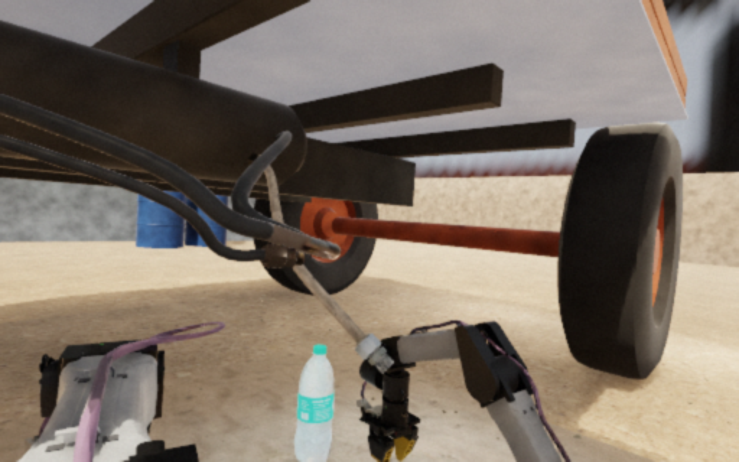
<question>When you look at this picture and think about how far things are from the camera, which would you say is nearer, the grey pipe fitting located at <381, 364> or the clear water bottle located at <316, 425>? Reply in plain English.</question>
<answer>The grey pipe fitting, it seems.</answer>
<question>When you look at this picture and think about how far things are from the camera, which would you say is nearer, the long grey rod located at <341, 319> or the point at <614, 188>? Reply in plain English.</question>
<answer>The long grey rod located at <341, 319>, it seems.</answer>
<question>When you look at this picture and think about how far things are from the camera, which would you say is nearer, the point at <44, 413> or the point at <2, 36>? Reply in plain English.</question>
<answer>The point at <44, 413>, it seems.</answer>
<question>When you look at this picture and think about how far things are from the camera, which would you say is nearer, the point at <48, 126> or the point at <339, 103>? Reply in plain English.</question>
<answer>The point at <48, 126>, it seems.</answer>
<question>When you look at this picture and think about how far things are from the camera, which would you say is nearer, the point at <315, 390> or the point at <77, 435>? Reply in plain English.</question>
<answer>The point at <77, 435>, it seems.</answer>
